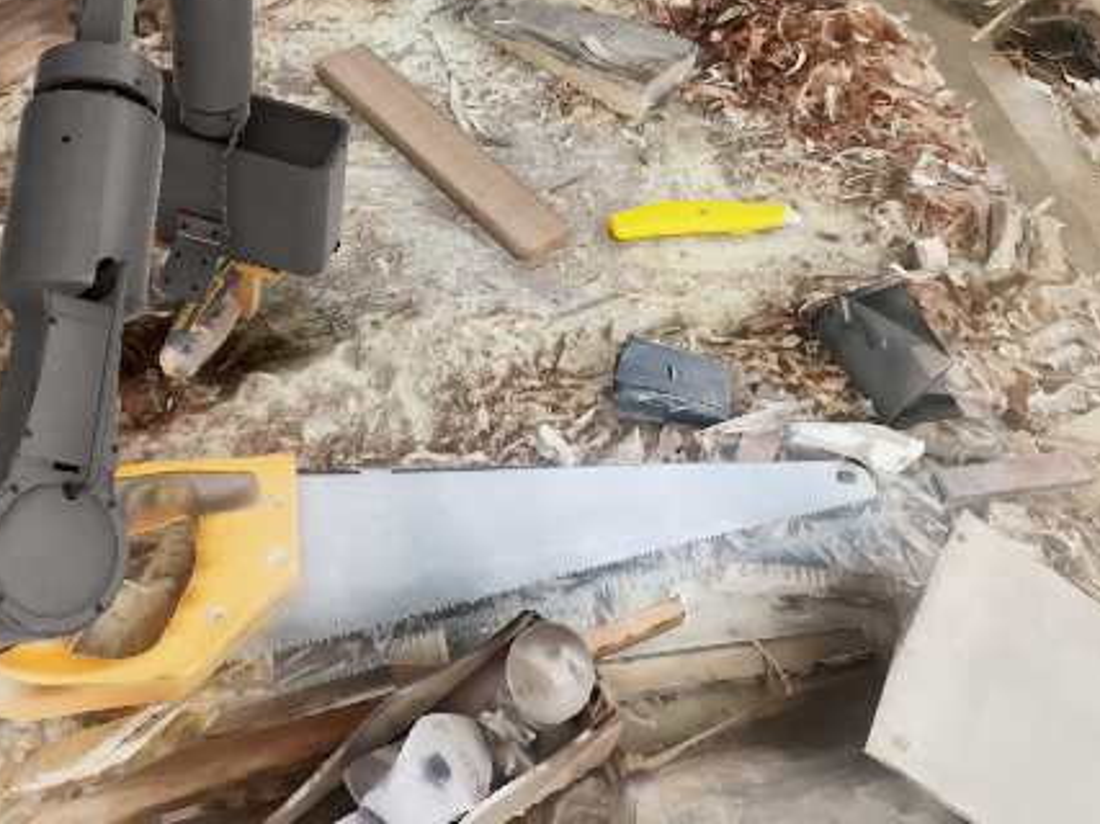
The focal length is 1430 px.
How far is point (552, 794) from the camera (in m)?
0.718
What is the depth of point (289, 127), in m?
0.778
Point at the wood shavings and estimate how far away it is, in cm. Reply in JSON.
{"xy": [1011, 356], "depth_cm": 98.3}
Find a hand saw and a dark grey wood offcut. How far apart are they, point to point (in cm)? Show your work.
Hand saw: at (294, 590), depth ≈ 75.6 cm
Dark grey wood offcut: at (598, 60), depth ≈ 114.1 cm
Difference in the image plane ≈ 36.7 cm
Depth difference = 114.1 - 75.6 = 38.5 cm
Distance = √(difference in the image plane² + depth difference²) = √(36.7² + 38.5²) = 53.2 cm
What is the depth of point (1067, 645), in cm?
76.6
